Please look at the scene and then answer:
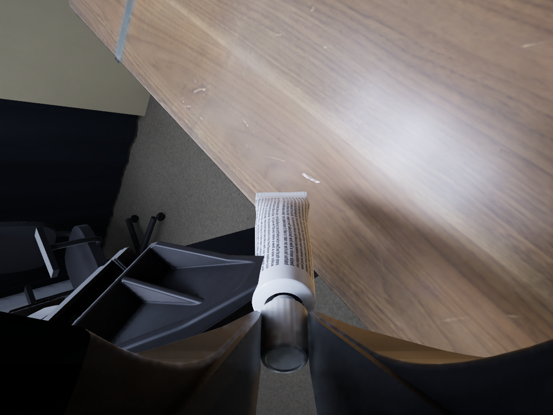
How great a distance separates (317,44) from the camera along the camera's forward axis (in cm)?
24.1

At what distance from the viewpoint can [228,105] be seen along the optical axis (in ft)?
1.022

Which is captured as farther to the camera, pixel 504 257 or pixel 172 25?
pixel 172 25

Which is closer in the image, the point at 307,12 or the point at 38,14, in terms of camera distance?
the point at 307,12

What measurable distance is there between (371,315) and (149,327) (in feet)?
0.597

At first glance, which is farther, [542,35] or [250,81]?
[250,81]

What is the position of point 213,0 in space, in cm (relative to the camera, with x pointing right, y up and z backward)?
(-6.6, 21.5, -30.6)

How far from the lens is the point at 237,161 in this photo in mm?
314

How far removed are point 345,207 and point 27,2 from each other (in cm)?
177.1

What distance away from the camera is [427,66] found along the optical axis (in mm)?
196

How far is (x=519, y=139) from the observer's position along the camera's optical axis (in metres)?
0.172

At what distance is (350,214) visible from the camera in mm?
242

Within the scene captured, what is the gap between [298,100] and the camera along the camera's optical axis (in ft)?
0.850

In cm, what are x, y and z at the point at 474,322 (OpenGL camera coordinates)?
(13.4, -7.8, -19.8)

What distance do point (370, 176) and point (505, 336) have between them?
0.136 m

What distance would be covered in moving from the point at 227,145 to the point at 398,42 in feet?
0.614

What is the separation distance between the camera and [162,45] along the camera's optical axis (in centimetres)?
36.7
